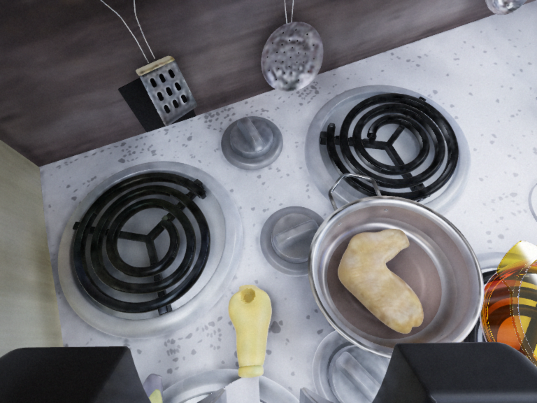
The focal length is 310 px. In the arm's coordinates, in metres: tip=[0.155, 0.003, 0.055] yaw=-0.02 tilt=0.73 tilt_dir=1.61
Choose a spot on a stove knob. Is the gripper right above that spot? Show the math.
Stove knob: pixel (251, 143)
Spot straight below the gripper: (267, 380)
Gap right in the image ≈ -0.012 m
Gap up in the image ≈ 0.170 m
Image right, in the arm's axes = (cos(yaw), sin(yaw)) = (cos(-0.02), sin(-0.02)) = (1.000, -0.020)
Image up, in the arm's axes = (-sin(yaw), cos(yaw)) = (0.020, 1.000)
Move = gap right × image right + gap up × image up = -0.012 × (1.000, -0.020) + 0.170 × (0.020, 1.000) = (-0.009, 0.170) m
New position = tip + move = (0.155, 0.003) + (-0.009, 0.170) = (0.146, 0.173) m
Distance to move = √((-0.009)² + 0.170²) = 0.170 m
Lined up (within 0.02 m)? 0.170 ≥ 0.02, so no
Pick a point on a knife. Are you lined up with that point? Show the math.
Knife: pixel (248, 310)
Spot straight below the gripper: (267, 380)
Gap right in the image ≈ -0.012 m
Gap up in the image ≈ 0.041 m
Image right, in the arm's axes = (cos(yaw), sin(yaw)) = (cos(-0.02), sin(-0.02)) = (1.000, -0.020)
Image up, in the arm's axes = (-sin(yaw), cos(yaw)) = (0.020, 1.000)
Move = gap right × image right + gap up × image up = -0.012 × (1.000, -0.020) + 0.041 × (0.020, 1.000) = (-0.011, 0.041) m
New position = tip + move = (0.155, 0.003) + (-0.011, 0.041) = (0.144, 0.044) m
Distance to move = √((-0.011)² + 0.041²) = 0.042 m
Lined up (within 0.02 m)? 0.042 ≥ 0.02, so no
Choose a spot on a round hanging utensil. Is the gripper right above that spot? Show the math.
Round hanging utensil: pixel (303, 73)
Spot straight below the gripper: (267, 380)
Gap right in the image ≈ 0.032 m
Gap up in the image ≈ 0.228 m
Image right, in the arm's axes = (cos(yaw), sin(yaw)) = (cos(-0.02), sin(-0.02)) = (1.000, -0.020)
Image up, in the arm's axes = (-sin(yaw), cos(yaw)) = (0.020, 1.000)
Move = gap right × image right + gap up × image up = 0.032 × (1.000, -0.020) + 0.228 × (0.020, 1.000) = (0.037, 0.227) m
New position = tip + move = (0.155, 0.003) + (0.037, 0.227) = (0.192, 0.230) m
Distance to move = √(0.037² + 0.227²) = 0.230 m
Lined up (within 0.02 m)? 0.230 ≥ 0.02, so no
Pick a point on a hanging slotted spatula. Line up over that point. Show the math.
Hanging slotted spatula: pixel (158, 69)
Spot straight below the gripper: (267, 380)
Gap right in the image ≈ -0.072 m
Gap up in the image ≈ 0.195 m
Image right, in the arm's axes = (cos(yaw), sin(yaw)) = (cos(-0.02), sin(-0.02)) = (1.000, -0.020)
Image up, in the arm's axes = (-sin(yaw), cos(yaw)) = (0.020, 1.000)
Move = gap right × image right + gap up × image up = -0.072 × (1.000, -0.020) + 0.195 × (0.020, 1.000) = (-0.068, 0.196) m
New position = tip + move = (0.155, 0.003) + (-0.068, 0.196) = (0.087, 0.199) m
Distance to move = √((-0.068)² + 0.196²) = 0.207 m
Lined up already (within 0.02 m)? 0.207 ≥ 0.02, so no
